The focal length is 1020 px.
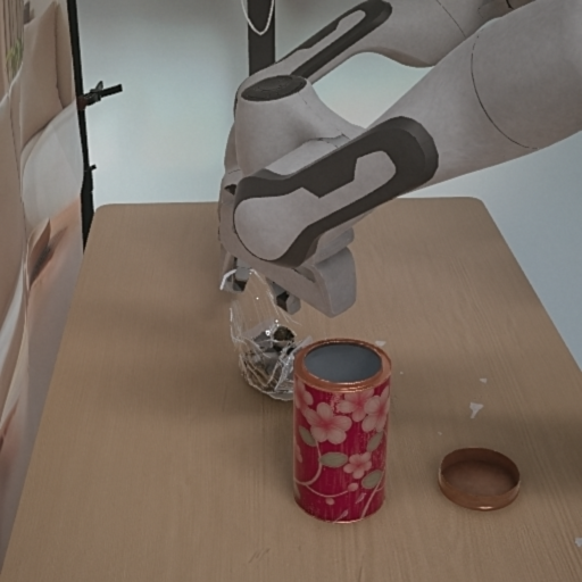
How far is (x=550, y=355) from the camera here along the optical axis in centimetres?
138.6

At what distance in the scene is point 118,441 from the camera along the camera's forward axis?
1.218m

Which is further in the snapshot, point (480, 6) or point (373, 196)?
point (480, 6)

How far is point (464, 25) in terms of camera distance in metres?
1.385

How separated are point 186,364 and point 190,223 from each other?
45.4 centimetres

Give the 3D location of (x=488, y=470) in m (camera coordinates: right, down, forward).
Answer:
(0.226, 0.205, 1.165)

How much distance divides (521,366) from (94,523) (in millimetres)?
603

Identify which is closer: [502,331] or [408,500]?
[408,500]

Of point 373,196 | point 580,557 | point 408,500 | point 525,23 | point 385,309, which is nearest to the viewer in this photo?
point 525,23

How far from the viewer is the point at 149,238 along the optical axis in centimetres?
171.4

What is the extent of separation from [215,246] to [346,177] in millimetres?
828

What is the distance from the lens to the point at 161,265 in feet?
5.332

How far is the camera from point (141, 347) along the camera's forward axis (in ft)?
4.616

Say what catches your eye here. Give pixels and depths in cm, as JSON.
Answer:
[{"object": "clear bag", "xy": [251, 309], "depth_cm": 137.5}, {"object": "tea bag", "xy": [274, 348], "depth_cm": 130.2}, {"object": "copper round lid", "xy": [493, 482], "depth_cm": 114.6}]

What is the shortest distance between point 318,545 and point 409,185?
0.418m

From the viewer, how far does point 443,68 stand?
82.6 centimetres

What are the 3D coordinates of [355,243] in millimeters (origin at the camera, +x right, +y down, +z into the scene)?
(107, -79, 1693)

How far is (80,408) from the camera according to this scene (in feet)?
4.194
